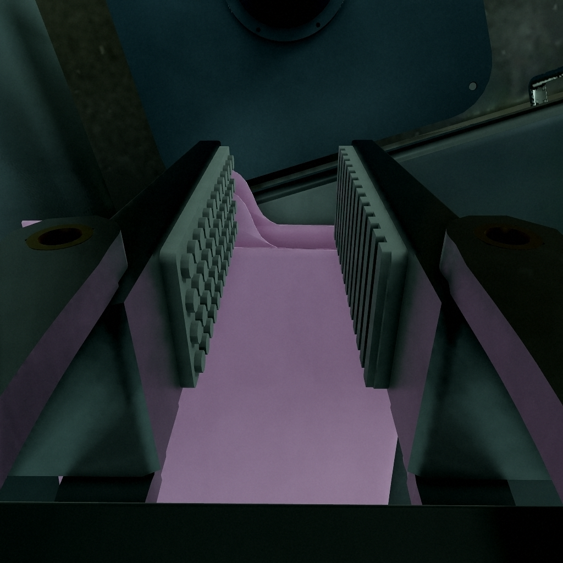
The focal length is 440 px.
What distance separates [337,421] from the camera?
0.152 meters

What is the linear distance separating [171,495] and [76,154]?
869mm

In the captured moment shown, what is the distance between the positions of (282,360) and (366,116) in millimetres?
623

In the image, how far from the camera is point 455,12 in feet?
2.123

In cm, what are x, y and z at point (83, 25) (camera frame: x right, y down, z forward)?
(-39.8, -51.7, 89.4)

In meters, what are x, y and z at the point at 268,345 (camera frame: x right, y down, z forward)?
(-0.004, 0.021, 0.146)

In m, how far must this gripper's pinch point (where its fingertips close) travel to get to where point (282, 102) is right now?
0.638

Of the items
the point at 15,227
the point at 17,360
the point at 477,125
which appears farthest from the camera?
the point at 15,227

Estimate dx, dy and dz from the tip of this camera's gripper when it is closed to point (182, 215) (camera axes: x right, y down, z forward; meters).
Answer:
(-0.015, 0.010, -0.039)

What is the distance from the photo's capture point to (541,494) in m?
0.168

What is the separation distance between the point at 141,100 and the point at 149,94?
0.051 feet

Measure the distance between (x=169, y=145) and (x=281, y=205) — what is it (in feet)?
2.039

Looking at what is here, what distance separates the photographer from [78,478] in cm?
5.3

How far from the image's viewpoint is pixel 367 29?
0.656m

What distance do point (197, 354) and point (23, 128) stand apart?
81.9 cm

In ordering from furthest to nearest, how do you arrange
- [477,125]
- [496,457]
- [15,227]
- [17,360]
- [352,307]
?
[15,227]
[477,125]
[352,307]
[496,457]
[17,360]

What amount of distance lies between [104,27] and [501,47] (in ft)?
2.612

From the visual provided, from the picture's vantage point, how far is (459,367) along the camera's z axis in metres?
0.043

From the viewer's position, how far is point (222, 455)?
15.6 centimetres

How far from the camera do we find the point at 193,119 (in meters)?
0.696

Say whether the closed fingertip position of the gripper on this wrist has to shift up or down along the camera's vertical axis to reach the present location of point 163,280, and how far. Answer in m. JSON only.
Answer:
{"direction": "down", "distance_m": 0.019}

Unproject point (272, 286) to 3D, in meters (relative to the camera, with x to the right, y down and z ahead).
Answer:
(-0.003, 0.001, 0.141)

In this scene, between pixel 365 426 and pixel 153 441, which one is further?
pixel 365 426

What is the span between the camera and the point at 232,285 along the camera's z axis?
0.141 metres

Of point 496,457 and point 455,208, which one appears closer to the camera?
point 496,457

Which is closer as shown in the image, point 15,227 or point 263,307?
point 263,307

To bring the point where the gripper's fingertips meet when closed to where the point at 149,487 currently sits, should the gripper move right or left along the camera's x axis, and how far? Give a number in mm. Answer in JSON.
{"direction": "left", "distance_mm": 16}
